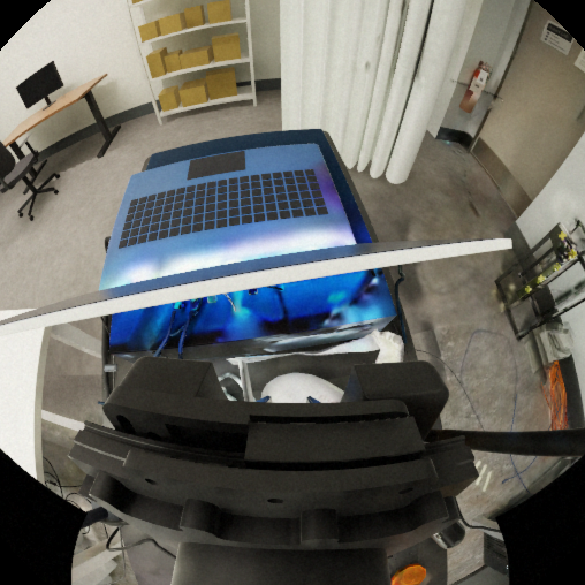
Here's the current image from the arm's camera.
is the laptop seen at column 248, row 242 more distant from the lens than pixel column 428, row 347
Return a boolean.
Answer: false
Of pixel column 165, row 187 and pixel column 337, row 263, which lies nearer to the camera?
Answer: pixel column 337, row 263
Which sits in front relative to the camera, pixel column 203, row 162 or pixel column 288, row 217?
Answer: pixel column 288, row 217
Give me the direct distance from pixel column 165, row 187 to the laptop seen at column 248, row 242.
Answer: approx. 0.218 metres
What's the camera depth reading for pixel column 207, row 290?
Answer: approx. 0.090 metres
